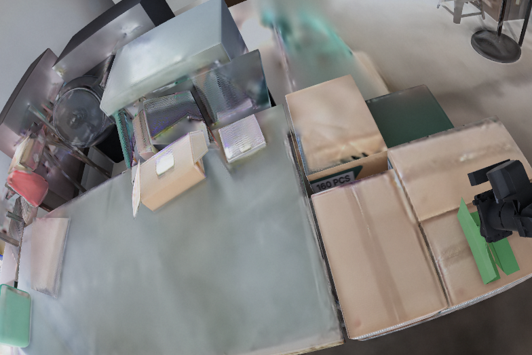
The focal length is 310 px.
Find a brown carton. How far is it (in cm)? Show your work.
Position in the image: (376, 283)
Edge pixels: (330, 269), (424, 238)
Size in the image = sqrt((424 - 330)**2 + (269 - 238)**2) = 99 px
Physical size ~ 27.5 cm
Depth = focal length * physical size / size in the image = 310 * 27.5 / 99 = 86.1 cm
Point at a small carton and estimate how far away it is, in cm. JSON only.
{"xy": [175, 172], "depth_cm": 104.3}
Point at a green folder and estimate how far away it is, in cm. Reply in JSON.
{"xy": [469, 226], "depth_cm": 69.5}
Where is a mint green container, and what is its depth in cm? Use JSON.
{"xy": [3, 308], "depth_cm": 87.5}
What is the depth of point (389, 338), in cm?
137.4
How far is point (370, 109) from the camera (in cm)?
130.6
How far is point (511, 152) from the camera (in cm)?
83.4
